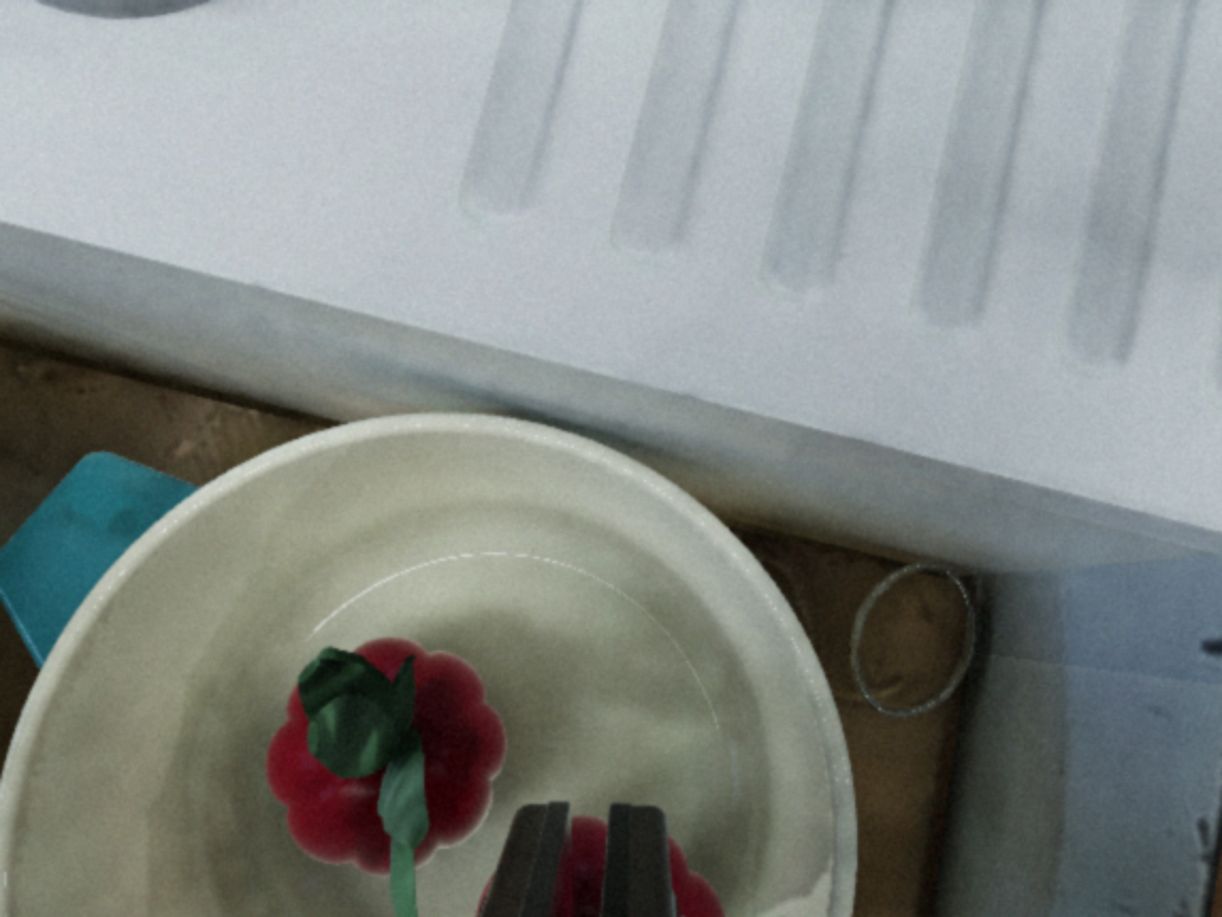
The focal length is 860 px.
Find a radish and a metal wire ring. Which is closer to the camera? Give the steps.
Radish: at (367, 743), depth: about 10.3 cm
Metal wire ring: at (856, 642), depth: about 18.7 cm
Depths: 10.3 < 18.7
Answer: radish
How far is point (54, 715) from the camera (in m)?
0.13
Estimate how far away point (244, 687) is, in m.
0.18
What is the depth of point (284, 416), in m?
0.21
